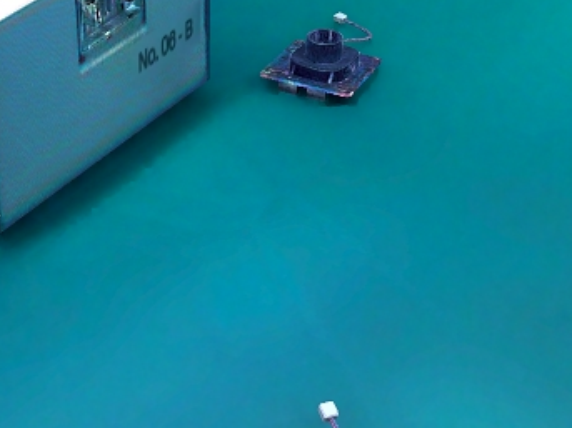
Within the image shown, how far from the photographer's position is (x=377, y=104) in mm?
575

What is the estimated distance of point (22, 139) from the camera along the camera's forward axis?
479 mm

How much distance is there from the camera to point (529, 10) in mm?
644

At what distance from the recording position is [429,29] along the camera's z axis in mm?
627

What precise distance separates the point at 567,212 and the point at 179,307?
5.71 inches

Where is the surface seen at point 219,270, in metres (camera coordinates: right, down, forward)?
(-0.022, 0.019, 0.484)

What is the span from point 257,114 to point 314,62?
33 mm

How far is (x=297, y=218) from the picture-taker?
510 mm

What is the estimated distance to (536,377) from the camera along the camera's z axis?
1.467 ft

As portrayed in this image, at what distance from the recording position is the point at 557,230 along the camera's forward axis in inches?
20.06

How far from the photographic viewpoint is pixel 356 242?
50.0 centimetres

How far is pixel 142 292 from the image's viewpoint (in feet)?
1.552

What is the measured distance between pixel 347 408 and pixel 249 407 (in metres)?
0.029

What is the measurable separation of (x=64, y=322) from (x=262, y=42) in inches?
7.71

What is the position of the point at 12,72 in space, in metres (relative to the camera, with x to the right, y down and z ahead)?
(-0.087, -0.045, 0.462)

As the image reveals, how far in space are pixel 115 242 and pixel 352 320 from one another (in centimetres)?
8.7

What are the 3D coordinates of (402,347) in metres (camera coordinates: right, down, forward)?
(0.036, 0.041, 0.456)
